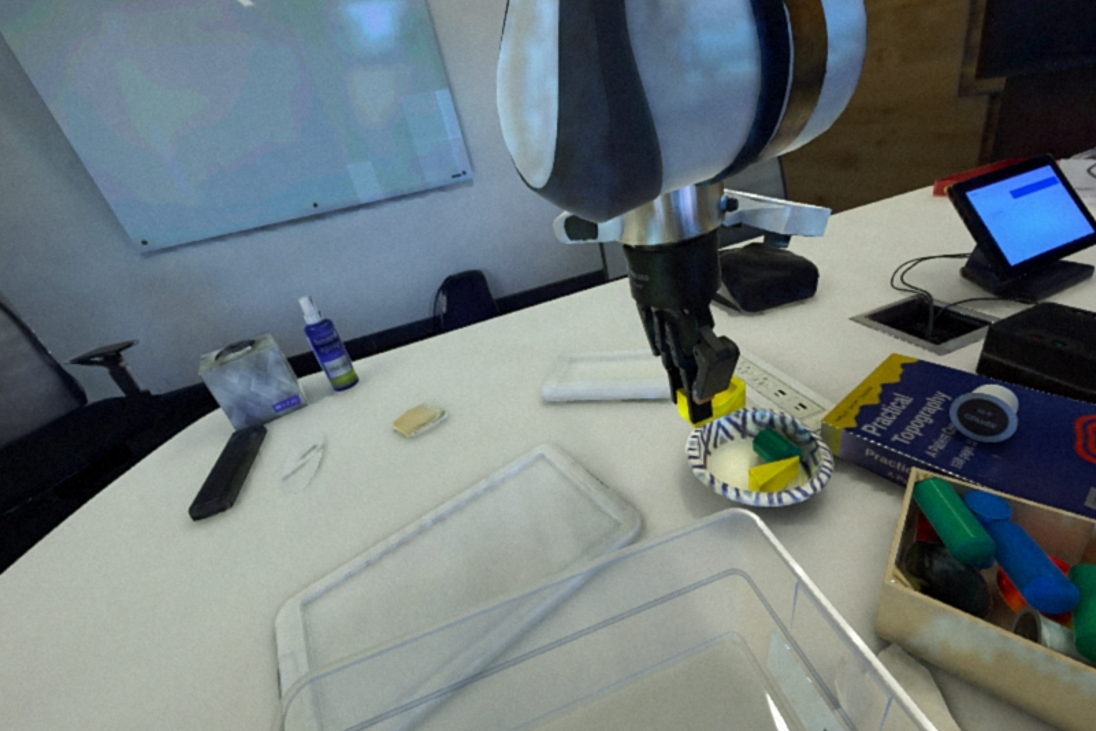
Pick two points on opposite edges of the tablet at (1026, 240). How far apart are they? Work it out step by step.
Physical span ≈ 23.4 cm
Endpoints: (1003, 167), (1045, 298)
Span in pixels = √((1045 − 1003)² + (298 − 167)²) = 138 px
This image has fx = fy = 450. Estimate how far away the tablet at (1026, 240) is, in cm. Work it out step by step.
Depth = focal length × physical span / span in pixels = 450 × 23.4 / 138 = 76.3 cm
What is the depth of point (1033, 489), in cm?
38.7
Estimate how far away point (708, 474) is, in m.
0.472
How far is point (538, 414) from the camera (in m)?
0.693
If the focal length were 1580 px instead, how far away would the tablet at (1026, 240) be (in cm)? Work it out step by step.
Depth = focal length × physical span / span in pixels = 1580 × 23.4 / 138 = 267.9 cm
